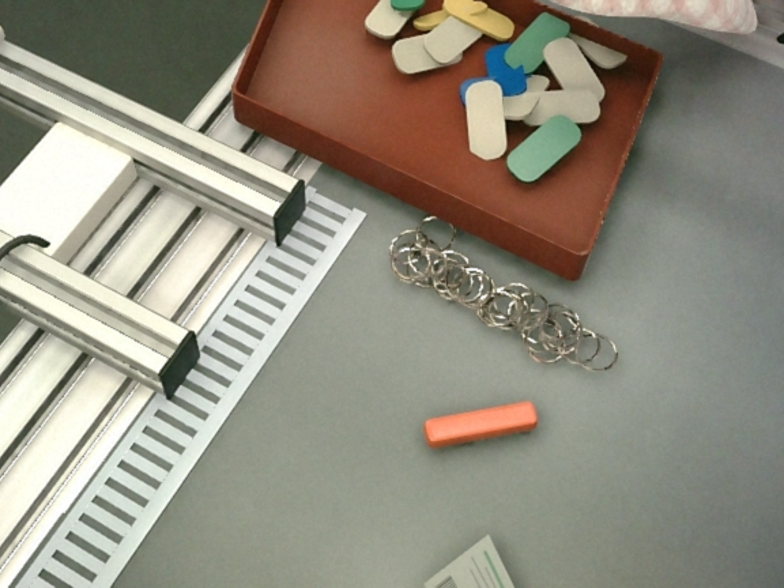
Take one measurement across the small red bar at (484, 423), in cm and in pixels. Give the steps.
True size ~ 5.9 cm
Edges: (424, 434), (536, 414)
Apparent size = sqrt((536 - 424)**2 + (434 - 414)**2) = 114 px
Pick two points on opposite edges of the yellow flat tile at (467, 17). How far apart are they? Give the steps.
True size ~ 5.1 cm
Edges: (432, 13), (513, 24)
Apparent size = sqrt((513 - 432)**2 + (24 - 13)**2) = 82 px
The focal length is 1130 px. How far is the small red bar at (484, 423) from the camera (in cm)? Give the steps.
Distance from the camera = focal length * true size / apparent size = 1130 * 5.9 / 114 = 58.5 cm
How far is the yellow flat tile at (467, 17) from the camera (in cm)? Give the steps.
Distance from the camera = focal length * true size / apparent size = 1130 * 5.1 / 82 = 70.3 cm
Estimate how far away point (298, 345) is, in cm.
61.7
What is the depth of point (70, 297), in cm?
61.0
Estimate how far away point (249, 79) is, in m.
0.694
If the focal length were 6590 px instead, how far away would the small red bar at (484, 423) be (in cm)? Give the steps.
Distance from the camera = focal length * true size / apparent size = 6590 * 5.9 / 114 = 341.1 cm
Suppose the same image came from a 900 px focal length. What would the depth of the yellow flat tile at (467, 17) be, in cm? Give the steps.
Distance from the camera = focal length * true size / apparent size = 900 * 5.1 / 82 = 56.0 cm
